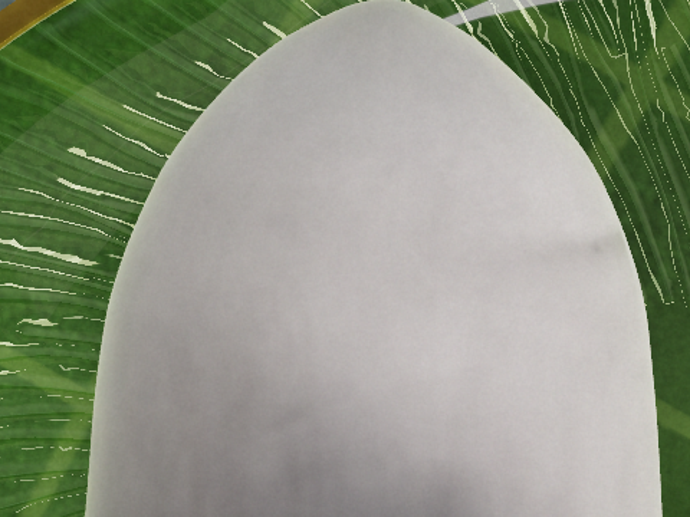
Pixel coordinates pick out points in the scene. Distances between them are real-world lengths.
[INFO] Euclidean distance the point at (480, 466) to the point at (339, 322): 1.5 cm.
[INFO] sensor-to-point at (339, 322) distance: 8.4 cm.
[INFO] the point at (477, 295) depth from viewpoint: 8.5 cm.
